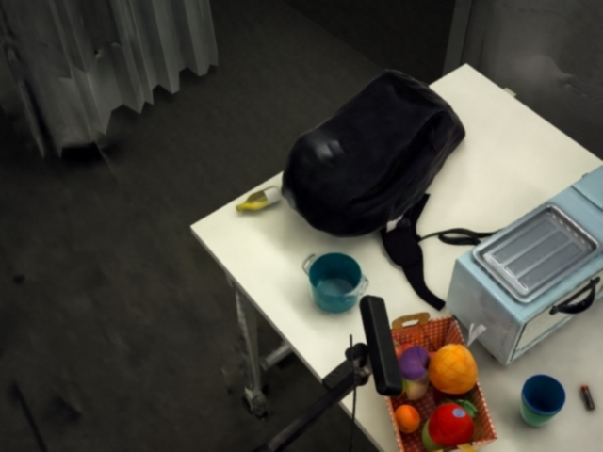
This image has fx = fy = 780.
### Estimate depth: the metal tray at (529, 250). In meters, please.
~1.5 metres

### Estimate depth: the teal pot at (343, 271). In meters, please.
~1.7 metres

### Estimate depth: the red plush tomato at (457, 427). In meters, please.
~1.4 metres

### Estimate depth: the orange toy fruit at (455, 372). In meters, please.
~1.4 metres

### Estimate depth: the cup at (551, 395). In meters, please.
~1.5 metres

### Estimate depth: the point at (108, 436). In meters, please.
~2.4 metres

